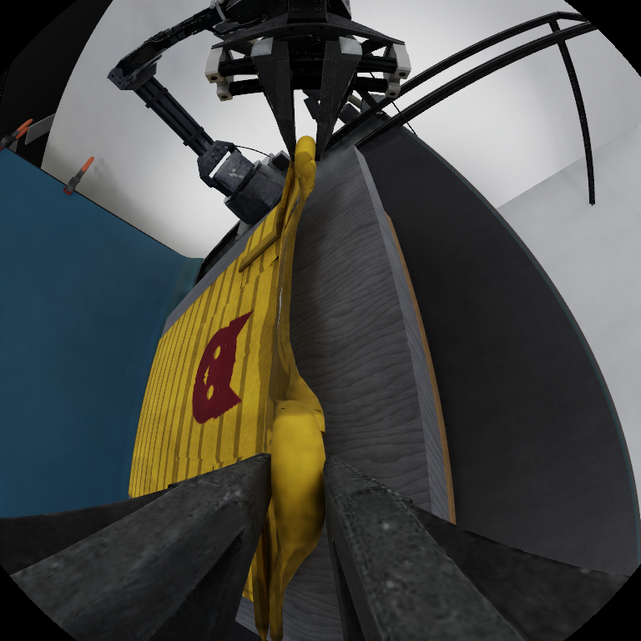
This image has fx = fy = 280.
[request] Which is nearer to the camera, would you say: point (123, 426) or point (385, 444)?
[reply] Point (385, 444) sits closer.
[request] Of point (275, 305) and point (309, 399), which one is farther from the camera?
[reply] Farther: point (275, 305)
[request] How far away does point (386, 101) sit from the point where this was shot (inches)?
[reply] Looks like 19.6 in.
[request] Please tell me the depth of point (251, 436) as seen from the camera. (Unit: inches)
[reply] About 6.0 in from the camera.
[request] Report the depth value at point (504, 482). (Unit: inches)
[reply] Estimated at 5.1 in.
